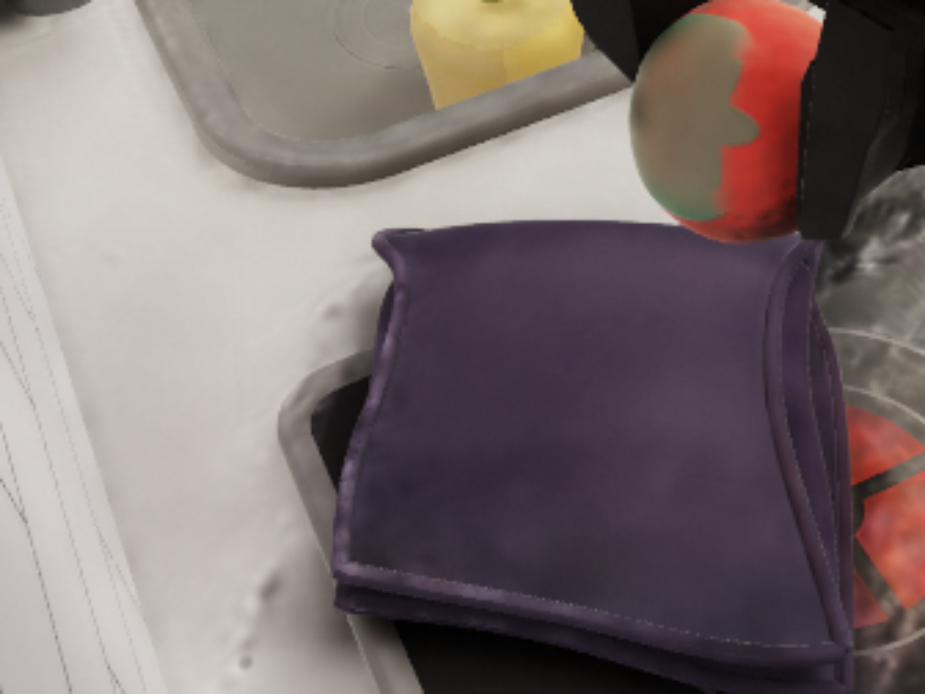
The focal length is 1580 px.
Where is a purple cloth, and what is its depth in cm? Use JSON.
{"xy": [543, 395], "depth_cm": 31.7}
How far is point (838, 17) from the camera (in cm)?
20.8
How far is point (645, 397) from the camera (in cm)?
31.5
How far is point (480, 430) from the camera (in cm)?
31.3
